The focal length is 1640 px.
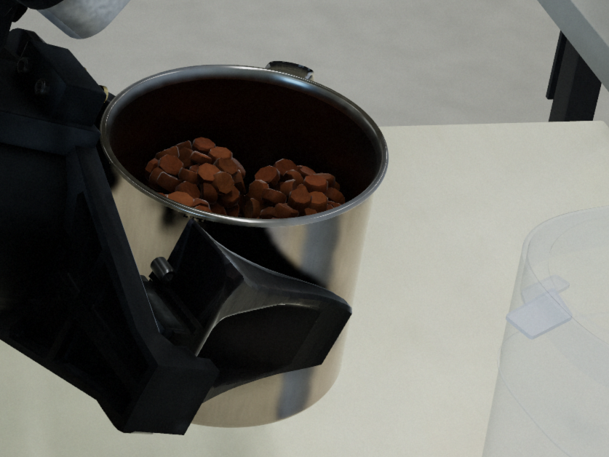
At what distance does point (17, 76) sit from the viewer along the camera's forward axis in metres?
0.424

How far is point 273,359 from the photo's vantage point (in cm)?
45.8

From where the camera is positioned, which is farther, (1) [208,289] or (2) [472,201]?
(2) [472,201]

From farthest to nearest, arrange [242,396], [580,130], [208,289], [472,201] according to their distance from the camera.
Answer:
[580,130]
[472,201]
[242,396]
[208,289]

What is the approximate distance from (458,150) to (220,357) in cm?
40.4

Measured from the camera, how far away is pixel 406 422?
0.643m

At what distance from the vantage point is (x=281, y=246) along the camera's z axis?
446 mm

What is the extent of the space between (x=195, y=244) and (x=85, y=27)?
63 millimetres

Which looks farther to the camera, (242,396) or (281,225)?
(242,396)

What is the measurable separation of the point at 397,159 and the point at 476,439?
21.2 cm

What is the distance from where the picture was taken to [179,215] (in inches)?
17.40

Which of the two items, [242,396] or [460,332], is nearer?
[242,396]

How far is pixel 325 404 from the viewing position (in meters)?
0.647

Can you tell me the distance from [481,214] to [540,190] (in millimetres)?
42

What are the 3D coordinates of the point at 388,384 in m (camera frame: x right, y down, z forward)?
(0.034, 0.063, 0.662)

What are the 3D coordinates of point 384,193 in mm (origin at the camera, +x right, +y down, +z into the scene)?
(38, -17, 786)

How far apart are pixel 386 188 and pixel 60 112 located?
0.391 meters

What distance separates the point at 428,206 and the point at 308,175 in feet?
0.934

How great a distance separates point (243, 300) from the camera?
0.416m

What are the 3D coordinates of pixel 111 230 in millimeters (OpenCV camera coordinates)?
(-48, 0, 405)

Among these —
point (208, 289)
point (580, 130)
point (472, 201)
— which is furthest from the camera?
point (580, 130)

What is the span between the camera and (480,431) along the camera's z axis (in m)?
0.644

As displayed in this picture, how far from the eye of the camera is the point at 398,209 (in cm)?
77.5
